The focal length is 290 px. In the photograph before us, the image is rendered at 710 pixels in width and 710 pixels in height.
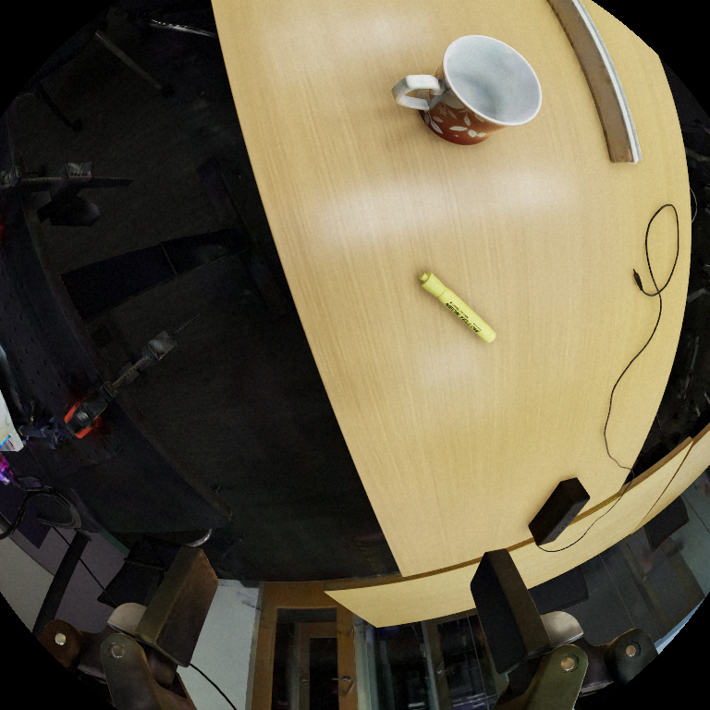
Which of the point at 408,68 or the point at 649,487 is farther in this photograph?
the point at 649,487

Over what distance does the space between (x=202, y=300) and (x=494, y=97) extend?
1121 millimetres

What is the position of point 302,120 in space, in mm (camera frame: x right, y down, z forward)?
(-53, -236, 227)

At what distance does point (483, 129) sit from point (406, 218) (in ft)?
0.404

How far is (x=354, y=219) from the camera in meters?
0.279

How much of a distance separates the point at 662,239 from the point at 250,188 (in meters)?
1.137

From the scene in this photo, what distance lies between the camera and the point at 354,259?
0.975 ft

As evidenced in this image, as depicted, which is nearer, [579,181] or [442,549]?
[579,181]

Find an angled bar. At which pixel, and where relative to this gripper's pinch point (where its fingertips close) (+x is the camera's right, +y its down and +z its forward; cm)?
(618, 153), offset (35.8, -33.8, 12.8)

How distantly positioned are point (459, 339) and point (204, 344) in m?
1.083

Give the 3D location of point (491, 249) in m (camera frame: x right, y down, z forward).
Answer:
(0.155, -0.121, 0.296)

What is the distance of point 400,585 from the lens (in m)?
0.697

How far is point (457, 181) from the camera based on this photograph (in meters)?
0.262

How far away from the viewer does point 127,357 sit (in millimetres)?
1041

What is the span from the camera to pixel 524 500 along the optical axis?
0.529 meters

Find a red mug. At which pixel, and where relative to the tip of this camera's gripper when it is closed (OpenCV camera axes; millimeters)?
(463, 103), offset (87, -258, 71)

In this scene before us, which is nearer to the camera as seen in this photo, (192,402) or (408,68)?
(408,68)

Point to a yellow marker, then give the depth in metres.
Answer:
[466,313], 0.311 metres

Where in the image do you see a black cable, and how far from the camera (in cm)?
(639, 283), 30.4 cm

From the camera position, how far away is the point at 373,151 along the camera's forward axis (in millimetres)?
247

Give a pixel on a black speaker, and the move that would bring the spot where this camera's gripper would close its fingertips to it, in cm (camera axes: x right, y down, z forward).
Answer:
(553, 523), offset (46.7, 32.9, 41.4)

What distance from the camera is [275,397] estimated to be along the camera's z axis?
4.087 feet
